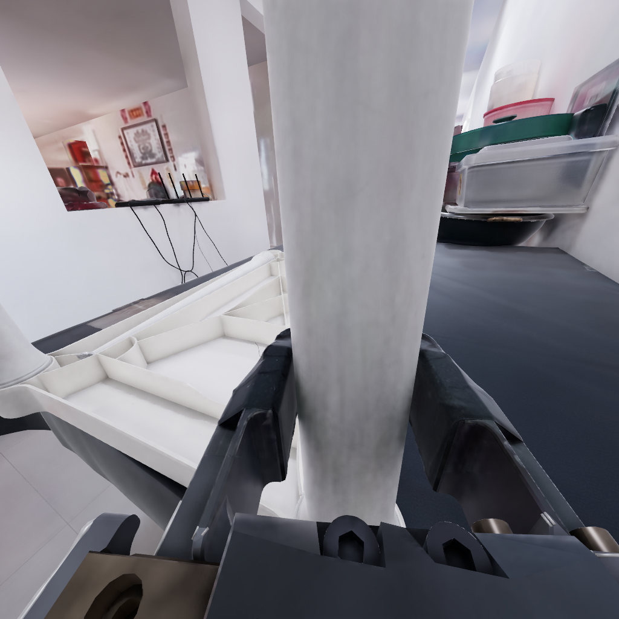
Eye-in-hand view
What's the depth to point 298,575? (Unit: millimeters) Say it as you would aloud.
Twenty-one millimetres.
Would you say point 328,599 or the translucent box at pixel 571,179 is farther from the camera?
The translucent box at pixel 571,179.
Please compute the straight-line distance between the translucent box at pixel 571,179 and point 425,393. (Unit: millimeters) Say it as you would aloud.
Eight hundred fifty-three millimetres.
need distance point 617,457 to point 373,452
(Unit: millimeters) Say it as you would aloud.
Two hundred sixty millimetres.
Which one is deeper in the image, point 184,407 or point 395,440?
Point 184,407.
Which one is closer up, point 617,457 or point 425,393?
Point 425,393.
